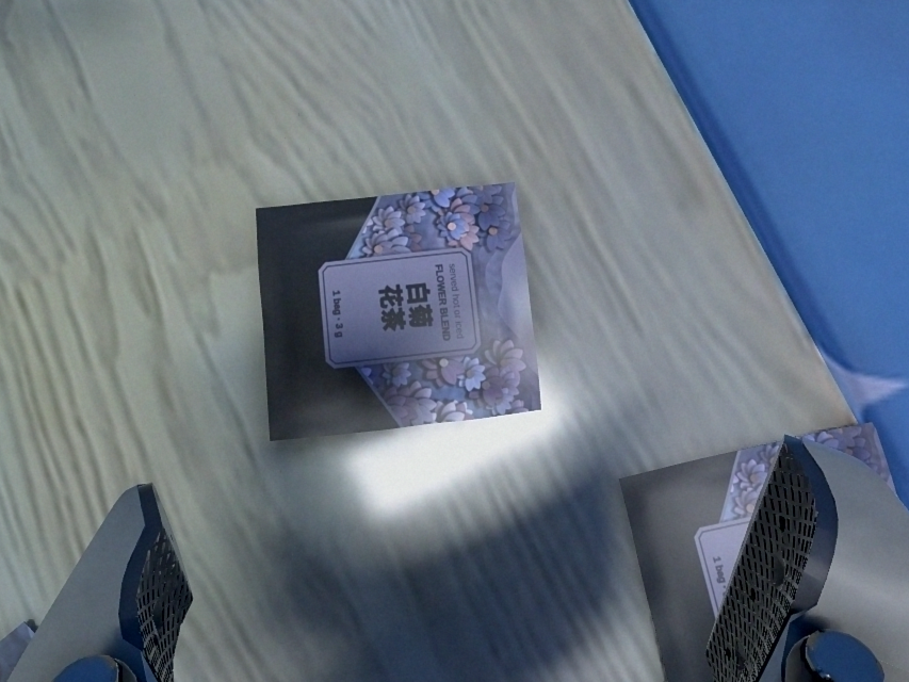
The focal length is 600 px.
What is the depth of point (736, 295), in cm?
21.1
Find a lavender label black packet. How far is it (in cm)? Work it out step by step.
Position in the image: (444, 281)
Edge pixels: (263, 325), (529, 297)
Apparent span = √((529 - 263)² + (325 - 297)²) = 267 px
True span ≈ 8.9 cm
Depth = focal length · true span / apparent span = 600 · 8.9 / 267 = 20.0 cm
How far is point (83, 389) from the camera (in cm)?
19.8
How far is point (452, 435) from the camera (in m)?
0.202
